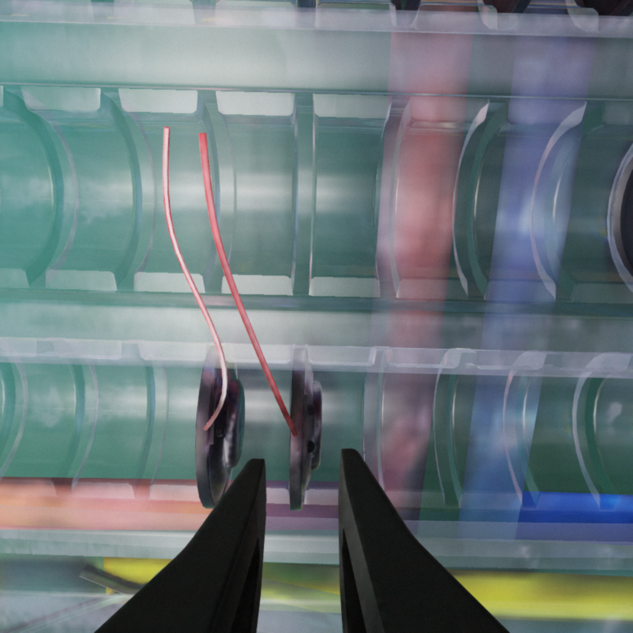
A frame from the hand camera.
Is the gap between the camera and the black round speaker located at x=305, y=429 smaller than 0.09 m? Answer yes or no.

No

In this picture, how far from the camera is the point at x=308, y=444? (Unit: meters) Roughly is fine.

0.12

Depth of the point at x=384, y=504 from the viewer? (Unit: meters) Roughly is fine.

0.08

camera to the point at x=145, y=588 distance pls
(Unit: meters) Roughly is fine.

0.07

